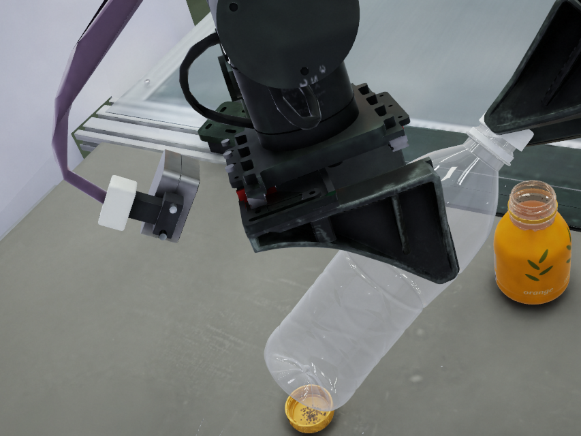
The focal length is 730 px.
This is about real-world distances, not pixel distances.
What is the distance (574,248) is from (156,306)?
0.415 meters

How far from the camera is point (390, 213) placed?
392mm

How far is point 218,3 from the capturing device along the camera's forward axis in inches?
11.01

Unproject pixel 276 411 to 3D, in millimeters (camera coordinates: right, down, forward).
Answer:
(-12, 166, 631)

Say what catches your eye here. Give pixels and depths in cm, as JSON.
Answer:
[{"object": "orange bottle", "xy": [547, 237], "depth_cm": 60.4}, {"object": "white bottle cap", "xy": [521, 139], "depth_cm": 41.4}]

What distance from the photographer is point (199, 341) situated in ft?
2.315

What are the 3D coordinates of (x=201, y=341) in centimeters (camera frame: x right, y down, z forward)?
(-8.5, 11.9, 70.5)

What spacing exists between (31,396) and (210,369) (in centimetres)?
17.7

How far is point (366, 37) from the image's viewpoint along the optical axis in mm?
1047

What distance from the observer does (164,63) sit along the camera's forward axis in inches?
44.07

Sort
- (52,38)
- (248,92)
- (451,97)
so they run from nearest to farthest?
(248,92) → (451,97) → (52,38)

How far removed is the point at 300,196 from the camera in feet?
1.227

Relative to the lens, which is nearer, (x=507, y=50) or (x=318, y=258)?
(x=318, y=258)

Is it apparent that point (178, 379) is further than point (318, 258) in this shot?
No

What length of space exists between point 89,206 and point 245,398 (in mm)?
371

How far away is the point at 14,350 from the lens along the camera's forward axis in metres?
0.750

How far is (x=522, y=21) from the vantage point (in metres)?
0.991
